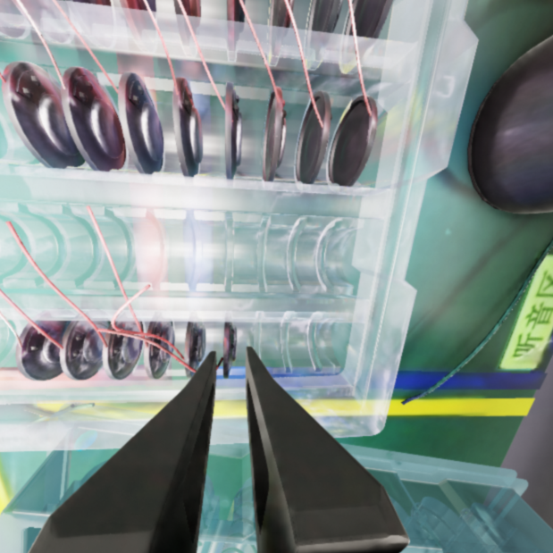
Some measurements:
### Could you estimate how far the black round speaker at (229, 355) is from the camera?
10.6 cm

### I want to know how far the green label at (539, 327) is from the camera.
20.0 cm

### Distance of the point at (406, 408) from the lens?
19.4 cm

### How far back from the lens is the point at (519, 140)?
13.4 cm

